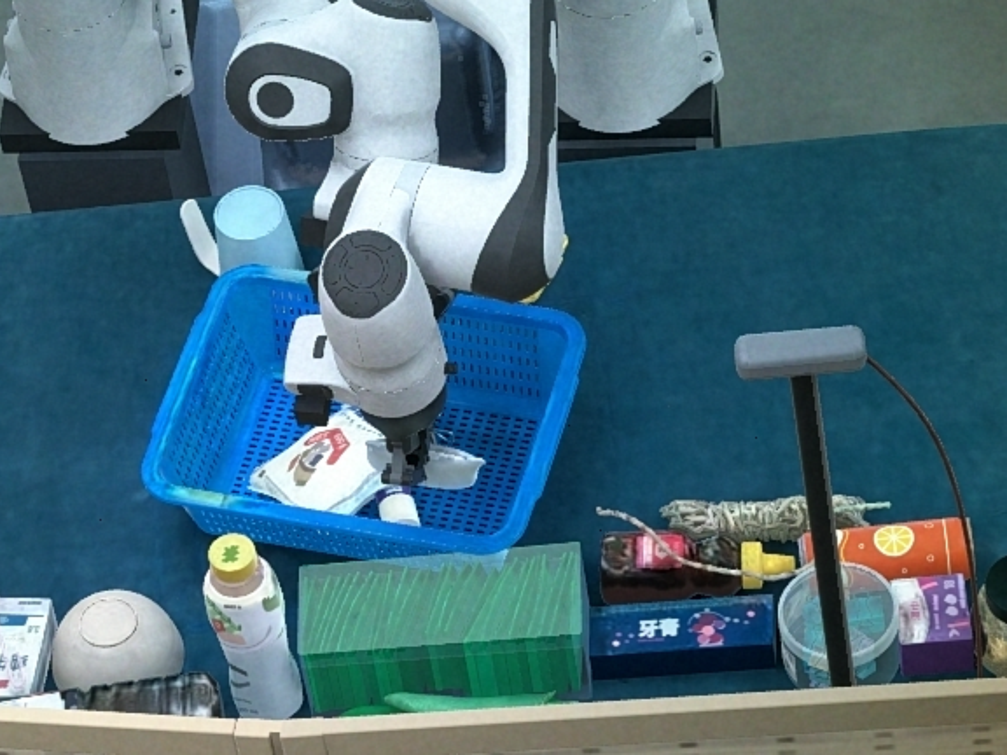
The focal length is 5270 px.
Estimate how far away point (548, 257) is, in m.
4.194
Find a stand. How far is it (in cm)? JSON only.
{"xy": [806, 359], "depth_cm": 361.5}
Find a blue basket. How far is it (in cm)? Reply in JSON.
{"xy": [252, 320], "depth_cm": 472.5}
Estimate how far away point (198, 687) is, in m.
4.478
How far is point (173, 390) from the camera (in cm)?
462.6
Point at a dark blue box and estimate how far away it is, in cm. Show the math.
Pixel: (644, 642)
Opposite edges: (589, 643), (775, 631)
Size in the image = √((775 - 589)² + (643 - 631)²) = 186 px
True size ≈ 15.9 cm
Distance from the camera = focal length · true size / size in the image = 5270 · 15.9 / 186 = 450.5 cm
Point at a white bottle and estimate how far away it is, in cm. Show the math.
Pixel: (257, 640)
Opposite edges: (223, 650), (286, 631)
Size in the image = √((286 - 223)² + (650 - 631)²) = 66 px
True size ≈ 5.5 cm
Distance from the camera = focal length · true size / size in the image = 5270 · 5.5 / 66 = 439.2 cm
